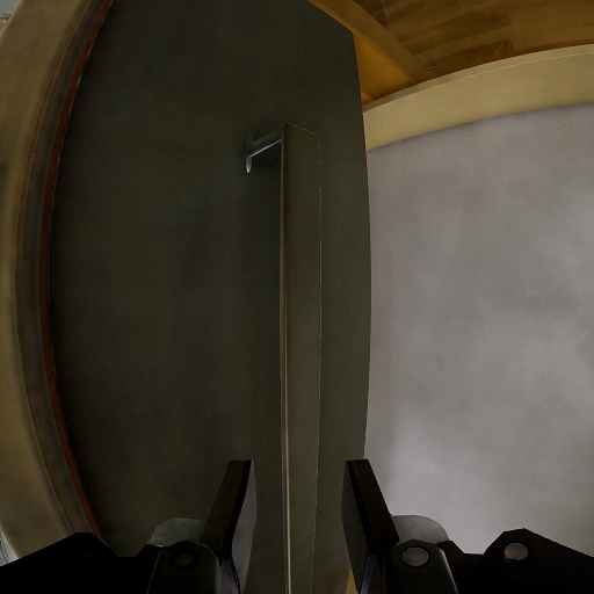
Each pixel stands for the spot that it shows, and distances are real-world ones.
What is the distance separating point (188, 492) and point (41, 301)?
109mm

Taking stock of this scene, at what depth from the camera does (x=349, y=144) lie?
192 mm

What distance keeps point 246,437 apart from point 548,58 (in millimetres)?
388

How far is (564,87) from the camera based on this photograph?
18.0cm

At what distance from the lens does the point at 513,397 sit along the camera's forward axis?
286 millimetres

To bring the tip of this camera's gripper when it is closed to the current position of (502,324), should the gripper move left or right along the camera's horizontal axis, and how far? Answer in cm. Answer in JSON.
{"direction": "right", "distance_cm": 23.8}

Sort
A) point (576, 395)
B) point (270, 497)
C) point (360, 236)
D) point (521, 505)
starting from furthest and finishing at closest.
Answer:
point (521, 505)
point (576, 395)
point (360, 236)
point (270, 497)

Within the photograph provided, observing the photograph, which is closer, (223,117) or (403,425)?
(223,117)

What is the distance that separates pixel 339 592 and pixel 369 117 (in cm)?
54.8

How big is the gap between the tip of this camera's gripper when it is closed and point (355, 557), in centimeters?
3.2

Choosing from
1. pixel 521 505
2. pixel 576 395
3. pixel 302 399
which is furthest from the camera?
pixel 521 505

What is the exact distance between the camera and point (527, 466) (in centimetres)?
26.0

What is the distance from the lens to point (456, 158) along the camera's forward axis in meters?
0.330

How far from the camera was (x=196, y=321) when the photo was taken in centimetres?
12.5

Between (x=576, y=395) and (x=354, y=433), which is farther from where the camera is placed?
(x=576, y=395)

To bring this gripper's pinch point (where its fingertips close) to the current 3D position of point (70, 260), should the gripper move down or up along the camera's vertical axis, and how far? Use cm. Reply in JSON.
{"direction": "up", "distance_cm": 7.1}

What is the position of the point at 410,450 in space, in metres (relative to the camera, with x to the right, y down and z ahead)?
(0.166, 0.226, 0.392)

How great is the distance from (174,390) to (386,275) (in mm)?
361

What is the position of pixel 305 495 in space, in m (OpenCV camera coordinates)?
(0.004, 0.097, 0.128)

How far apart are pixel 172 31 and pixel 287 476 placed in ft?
0.717

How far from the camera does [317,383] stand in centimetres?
12.9

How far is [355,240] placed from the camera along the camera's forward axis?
0.196m

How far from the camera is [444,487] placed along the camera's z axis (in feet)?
1.127

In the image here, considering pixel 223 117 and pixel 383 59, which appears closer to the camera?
pixel 223 117

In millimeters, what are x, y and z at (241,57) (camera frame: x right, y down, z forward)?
(-30, -131, 131)

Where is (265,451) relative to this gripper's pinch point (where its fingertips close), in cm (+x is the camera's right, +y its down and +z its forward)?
(-1.8, 2.5, 6.7)

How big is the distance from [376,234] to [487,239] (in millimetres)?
166
